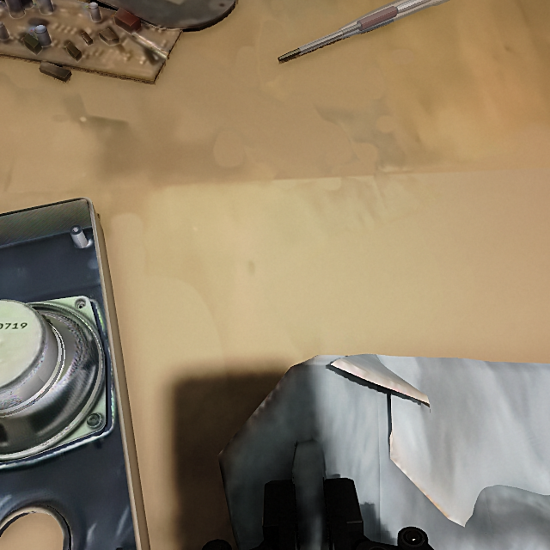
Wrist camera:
- How far in front of the end effector tip, along its axis, is the brown circuit board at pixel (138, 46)?
- 23.6 centimetres
- Sideways and up-down adjustment to point the claw at the clear handled screwdriver?
- right by 7.2 centimetres and up by 14.6 centimetres
- What two moves in the plane at right angles to the fingers would put the TCP in line with the brown circuit board?
- left by 8.9 centimetres and up by 12.4 centimetres
- remaining fingertip advance to the clear handled screwdriver?
- 25.7 centimetres
